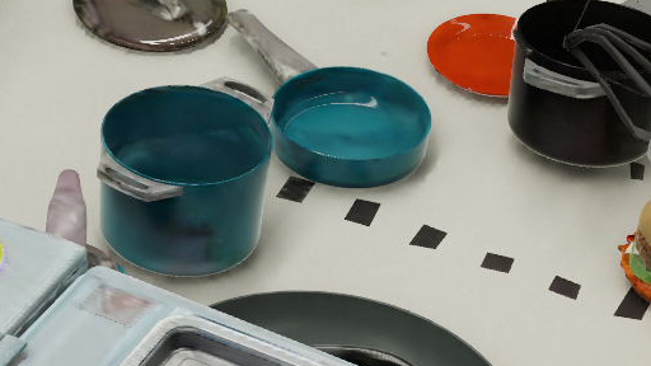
The nearer to the camera, of the spot at pixel (x=162, y=300) and the teal pan at pixel (x=388, y=130), is the spot at pixel (x=162, y=300).
The camera is separated from the pot lid at pixel (x=139, y=9) by 8.5 feet.
Measured from the camera, the spot at pixel (x=268, y=12) is 8.6 feet away.
The segment joining the teal pan at pixel (x=388, y=130) and the pot lid at pixel (x=139, y=9) has a length of 0.7 feet.
